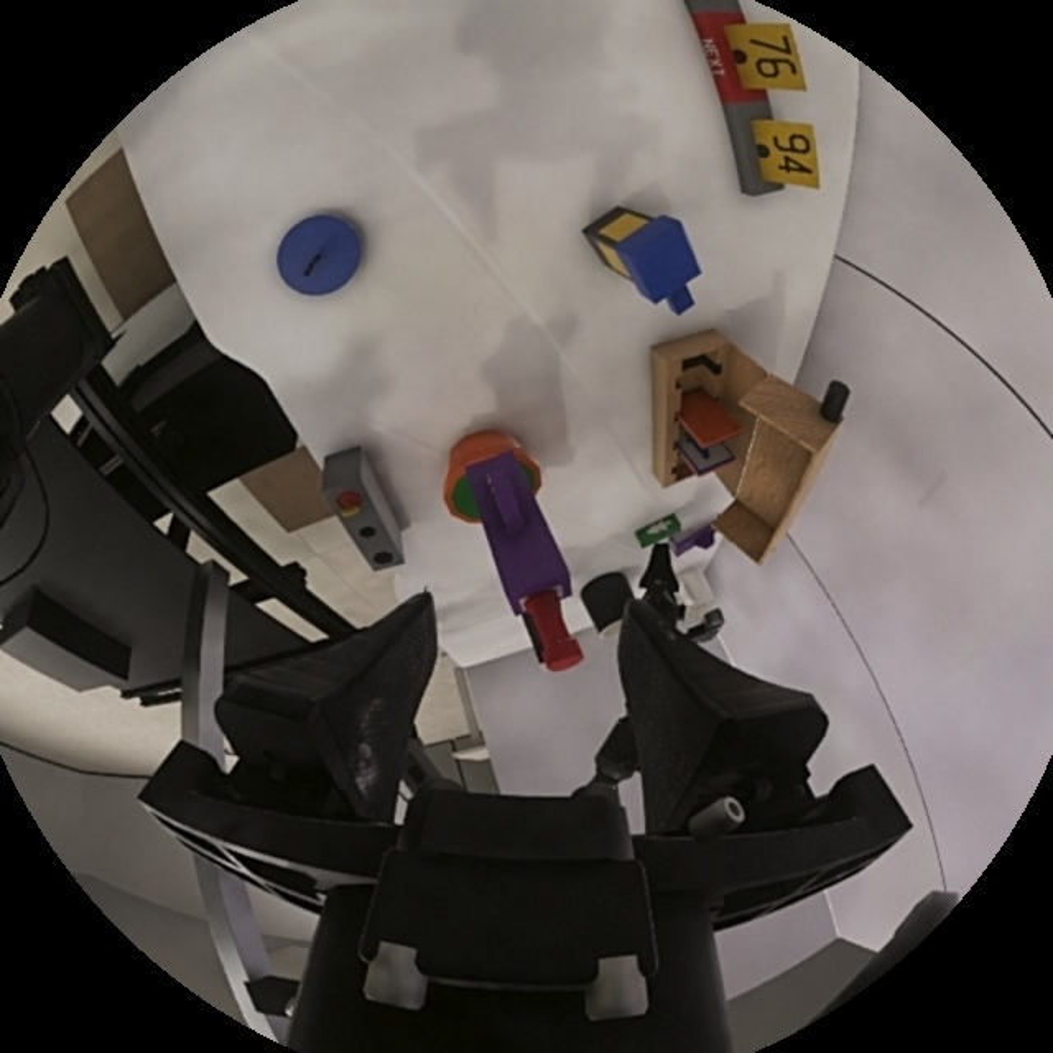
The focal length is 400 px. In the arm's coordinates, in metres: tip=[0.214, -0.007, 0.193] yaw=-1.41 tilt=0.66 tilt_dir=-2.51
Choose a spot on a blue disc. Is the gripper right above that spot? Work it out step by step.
Blue disc: at (308, 255)
Where the gripper would land: (431, 319)
Offset right in the picture ≈ -0.072 m
Offset up in the picture ≈ 0.072 m
Picture right, in the arm's axes = (cos(yaw), sin(yaw)) = (cos(-1.41), sin(-1.41)) = (0.160, -0.987)
Picture up, in the arm's axes = (-sin(yaw), cos(yaw)) = (0.987, 0.160)
Move = offset right × picture right + offset up × picture up = -0.072 × (0.160, -0.987) + 0.072 × (0.987, 0.160) = (0.060, 0.083) m
New position = tip + move = (0.214, -0.007) + (0.060, 0.083) = (0.274, 0.076) m
Length of the move = √(0.060² + 0.083²) = 0.102 m
Lined up (within 0.02 m)? 0.102 ≥ 0.02, so no
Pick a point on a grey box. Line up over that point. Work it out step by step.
Grey box: at (375, 542)
Where the gripper would land: (431, 319)
Offset right in the picture ≈ -0.093 m
Offset up in the picture ≈ -0.185 m
Picture right, in the arm's axes = (cos(yaw), sin(yaw)) = (cos(-1.41), sin(-1.41)) = (0.160, -0.987)
Picture up, in the arm's axes = (-sin(yaw), cos(yaw)) = (0.987, 0.160)
Move = offset right × picture right + offset up × picture up = -0.093 × (0.160, -0.987) + (-0.185) × (0.987, 0.160) = (-0.197, 0.062) m
New position = tip + move = (0.214, -0.007) + (-0.197, 0.062) = (0.017, 0.055) m
Length of the move = √((-0.197)² + 0.062²) = 0.207 m
Lined up to begin with (within 0.02 m)? 0.207 ≥ 0.02, so no
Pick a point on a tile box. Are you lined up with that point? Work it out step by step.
Tile box: at (800, 423)
Where the gripper would land: (431, 319)
Offset right in the picture ≈ 0.247 m
Offset up in the picture ≈ -0.034 m
Picture right, in the arm's axes = (cos(yaw), sin(yaw)) = (cos(-1.41), sin(-1.41)) = (0.160, -0.987)
Picture up, in the arm's axes = (-sin(yaw), cos(yaw)) = (0.987, 0.160)
Move = offset right × picture right + offset up × picture up = 0.247 × (0.160, -0.987) + (-0.034) × (0.987, 0.160) = (0.006, -0.249) m
New position = tip + move = (0.214, -0.007) + (0.006, -0.249) = (0.220, -0.256) m
Length of the move = √(0.006² + (-0.249)²) = 0.249 m
Lined up (within 0.02 m)? 0.249 ≥ 0.02, so no
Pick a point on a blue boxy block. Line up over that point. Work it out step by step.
Blue boxy block: at (640, 260)
Where the gripper would land: (431, 319)
Offset right in the picture ≈ 0.116 m
Offset up in the picture ≈ 0.058 m
Picture right, in the arm's axes = (cos(yaw), sin(yaw)) = (cos(-1.41), sin(-1.41)) = (0.160, -0.987)
Picture up, in the arm's axes = (-sin(yaw), cos(yaw)) = (0.987, 0.160)
Move = offset right × picture right + offset up × picture up = 0.116 × (0.160, -0.987) + 0.058 × (0.987, 0.160) = (0.076, -0.105) m
New position = tip + move = (0.214, -0.007) + (0.076, -0.105) = (0.290, -0.112) m
Length of the move = √(0.076² + (-0.105)²) = 0.130 m
Lined up to begin with (within 0.02 m)? 0.130 ≥ 0.02, so no
